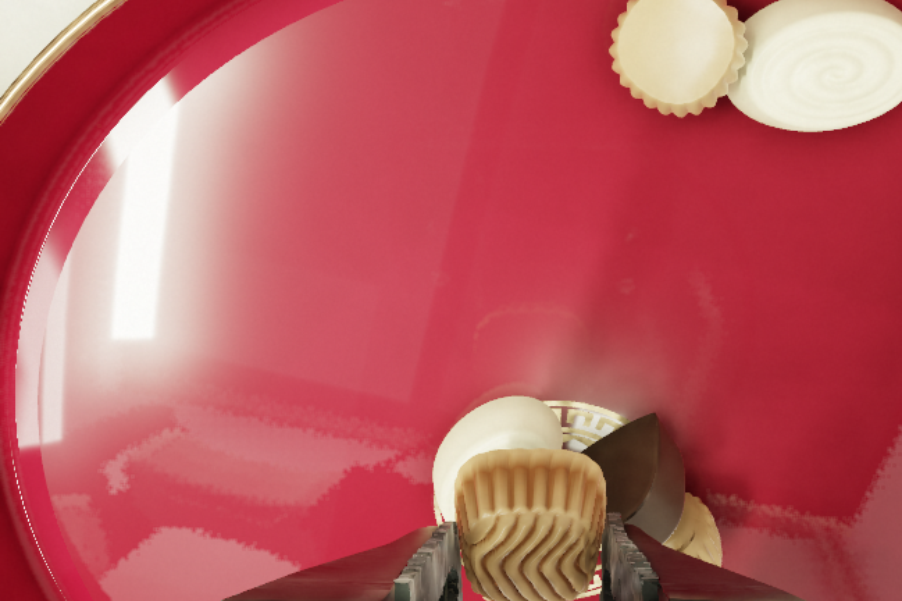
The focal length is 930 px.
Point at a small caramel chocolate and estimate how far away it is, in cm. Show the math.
Pixel: (685, 60)
Edges: (627, 10), (730, 83)
Span in the image = √((730 - 627)² + (83 - 10)²) = 126 px
Real span ≈ 2.4 cm
Distance from the camera = focal length · real span / span in the image = 930 · 2.4 / 126 = 17.7 cm
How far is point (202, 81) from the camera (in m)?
0.194
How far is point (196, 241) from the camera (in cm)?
20.9
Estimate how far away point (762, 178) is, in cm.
20.3
